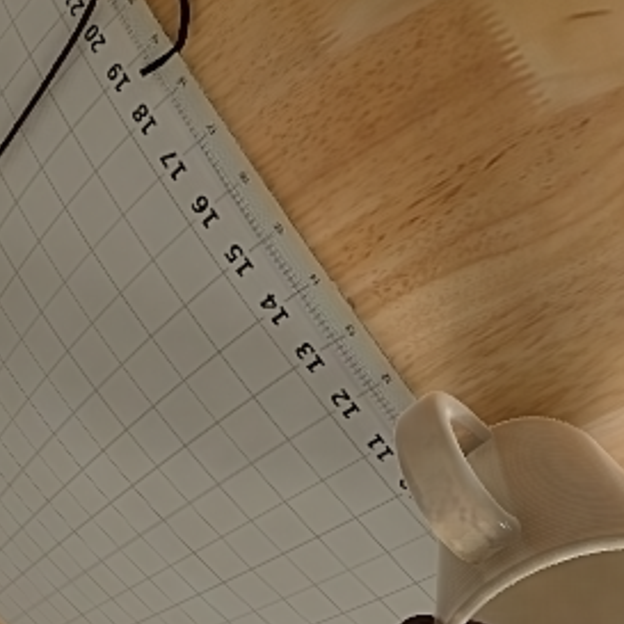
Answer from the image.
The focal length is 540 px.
Q: The surface at (x=492, y=136) closer than the surface at (x=462, y=536)?
A: no
Q: What distance is there between the surface at (x=364, y=108) and the surface at (x=462, y=536)?
A: 6.2 inches
Q: What's the z-distance of the surface at (x=412, y=124) from the camera?
A: 7.7 inches
Q: Out of the surface at (x=364, y=108) and the surface at (x=44, y=430), which is closer in?
A: the surface at (x=364, y=108)
